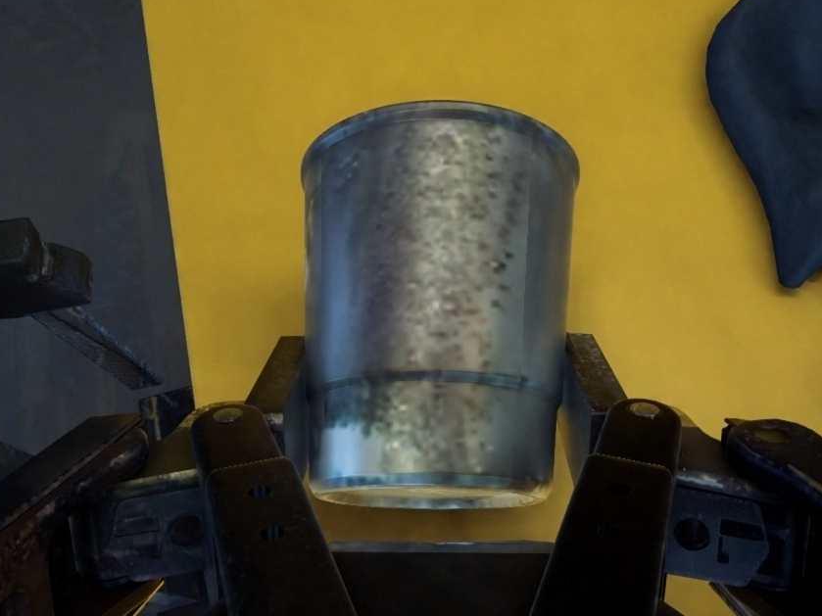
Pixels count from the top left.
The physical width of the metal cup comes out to 0.05 m.
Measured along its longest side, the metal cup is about 0.09 m.
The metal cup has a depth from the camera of 0.13 m.
